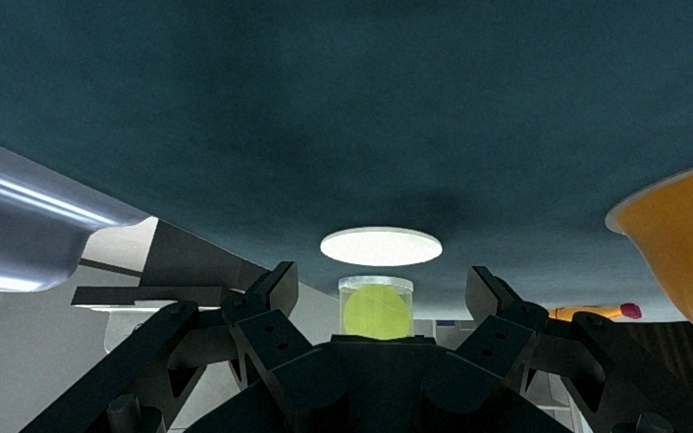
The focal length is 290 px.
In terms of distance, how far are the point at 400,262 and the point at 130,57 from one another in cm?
17.2

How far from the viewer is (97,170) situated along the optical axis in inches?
4.45

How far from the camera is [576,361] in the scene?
3.30 inches

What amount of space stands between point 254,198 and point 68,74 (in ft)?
0.207

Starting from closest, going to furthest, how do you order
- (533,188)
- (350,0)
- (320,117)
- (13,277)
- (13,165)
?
(350,0) < (320,117) < (533,188) < (13,165) < (13,277)

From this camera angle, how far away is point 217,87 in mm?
72

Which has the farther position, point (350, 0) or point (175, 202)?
point (175, 202)

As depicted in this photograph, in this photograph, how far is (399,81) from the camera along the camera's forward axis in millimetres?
65

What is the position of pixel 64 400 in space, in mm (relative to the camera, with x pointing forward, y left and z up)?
(67, 58, -39)

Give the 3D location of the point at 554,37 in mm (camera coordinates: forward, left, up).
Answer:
(52, -39, 33)

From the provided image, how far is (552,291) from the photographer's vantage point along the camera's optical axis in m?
0.292

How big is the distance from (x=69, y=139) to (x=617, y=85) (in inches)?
5.71

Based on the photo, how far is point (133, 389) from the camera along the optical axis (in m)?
0.072

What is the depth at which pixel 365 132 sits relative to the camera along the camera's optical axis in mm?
81

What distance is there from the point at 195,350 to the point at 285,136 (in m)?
0.075

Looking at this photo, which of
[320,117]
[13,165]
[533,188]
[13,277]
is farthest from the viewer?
[13,277]

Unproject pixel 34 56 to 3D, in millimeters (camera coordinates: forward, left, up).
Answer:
(69, 63, 33)

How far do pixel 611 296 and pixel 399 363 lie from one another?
38.1 cm

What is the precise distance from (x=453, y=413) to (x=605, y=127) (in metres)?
0.079

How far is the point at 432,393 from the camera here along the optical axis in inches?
2.07

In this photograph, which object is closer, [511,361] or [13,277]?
[511,361]

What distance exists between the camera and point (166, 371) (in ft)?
0.277

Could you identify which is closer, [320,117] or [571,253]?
[320,117]
